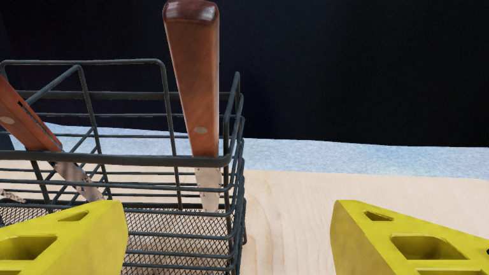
Side of the brown-handled knife at pixel (11, 197) with respect to the end effector: left or right?
1. left
2. right
1

Is the knife at pixel (197, 91) at a distance of less than 3 cm from the tips of the gripper fingers?
1. Yes
2. No
2

What is the lateral distance, with direction, from the gripper tips to the point at (200, 28)?
0.9 cm to the left

Relative to my fingertips, how far to the side is the point at (78, 93)?
1. 10.7 cm to the right
2. 10.7 cm to the left
2

I'm aiming for the point at (82, 73): left or right from here?
1. right
2. left
2

How far forward is the black wire utensil holder at pixel (239, 218), measured from the fingertips along where the gripper points?
1. 10.1 cm
2. 4.6 cm
1

